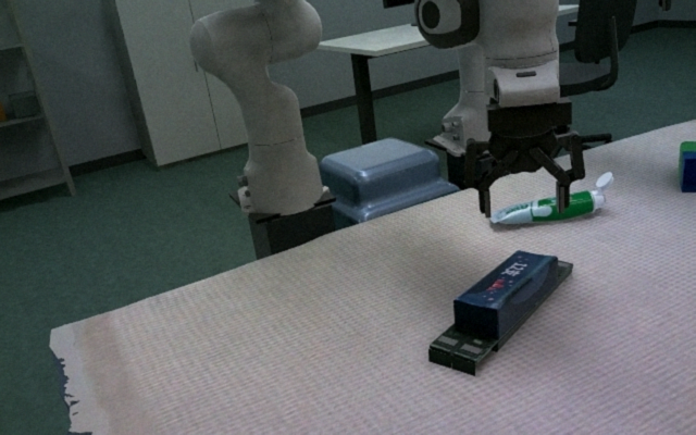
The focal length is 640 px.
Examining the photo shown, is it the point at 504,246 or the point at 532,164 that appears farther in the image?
the point at 504,246

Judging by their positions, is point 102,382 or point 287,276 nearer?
point 102,382

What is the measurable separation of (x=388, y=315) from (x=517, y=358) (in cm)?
18.8

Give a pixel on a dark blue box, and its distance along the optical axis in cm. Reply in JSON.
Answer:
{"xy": [533, 276], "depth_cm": 78.9}

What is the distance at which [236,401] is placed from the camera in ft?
2.392

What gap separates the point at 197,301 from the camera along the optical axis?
3.158 feet

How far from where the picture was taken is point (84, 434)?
712 mm

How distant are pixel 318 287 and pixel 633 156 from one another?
0.740m

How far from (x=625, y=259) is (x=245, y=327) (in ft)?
1.794

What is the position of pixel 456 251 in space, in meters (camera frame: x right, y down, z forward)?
(0.170, 0.054, 1.002)

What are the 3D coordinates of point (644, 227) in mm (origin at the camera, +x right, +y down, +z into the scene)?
(462, 16, 994)

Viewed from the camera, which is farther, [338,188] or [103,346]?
[338,188]

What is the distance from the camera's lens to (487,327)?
74.2 cm

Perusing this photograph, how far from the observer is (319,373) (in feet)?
2.486

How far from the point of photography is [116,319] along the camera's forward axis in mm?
947

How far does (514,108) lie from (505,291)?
0.216 meters

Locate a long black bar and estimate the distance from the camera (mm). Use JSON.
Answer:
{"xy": [445, 344], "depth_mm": 745}

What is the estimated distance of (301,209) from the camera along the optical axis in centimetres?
124.8

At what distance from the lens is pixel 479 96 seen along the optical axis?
4.540 feet
